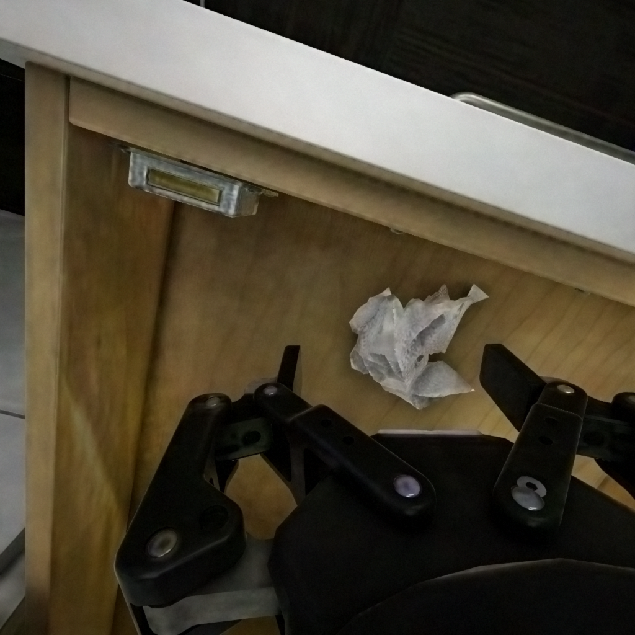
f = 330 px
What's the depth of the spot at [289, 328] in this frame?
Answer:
It's about 210 mm away.
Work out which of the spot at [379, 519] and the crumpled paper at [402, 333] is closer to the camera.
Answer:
The spot at [379, 519], by the look of it.
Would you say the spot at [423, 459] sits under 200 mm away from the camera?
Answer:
Yes
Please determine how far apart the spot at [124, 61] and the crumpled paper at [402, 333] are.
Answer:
Estimated: 128 mm.
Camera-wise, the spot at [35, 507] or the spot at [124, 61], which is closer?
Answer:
Looks like the spot at [124, 61].
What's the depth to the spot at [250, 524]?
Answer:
Somewhere near 270 mm.
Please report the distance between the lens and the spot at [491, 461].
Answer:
I'd say 85 mm.
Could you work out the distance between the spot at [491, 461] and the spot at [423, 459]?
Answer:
Best guess: 17 mm.
